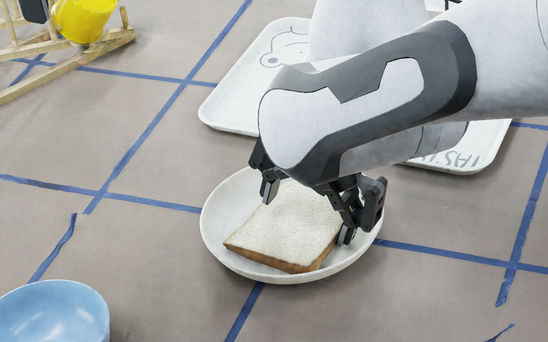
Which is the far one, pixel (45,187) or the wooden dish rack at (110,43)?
I think the wooden dish rack at (110,43).

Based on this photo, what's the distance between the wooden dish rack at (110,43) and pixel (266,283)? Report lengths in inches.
21.4 inches or so.

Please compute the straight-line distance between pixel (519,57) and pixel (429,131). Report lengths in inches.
My estimate is 8.1 inches.

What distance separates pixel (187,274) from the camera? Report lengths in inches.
I'd estimate 43.4 inches.

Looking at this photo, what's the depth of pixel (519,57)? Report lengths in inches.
25.1 inches from the camera.

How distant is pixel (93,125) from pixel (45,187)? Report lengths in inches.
Around 5.0 inches, point to point.

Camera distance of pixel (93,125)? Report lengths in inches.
52.7 inches, roughly.

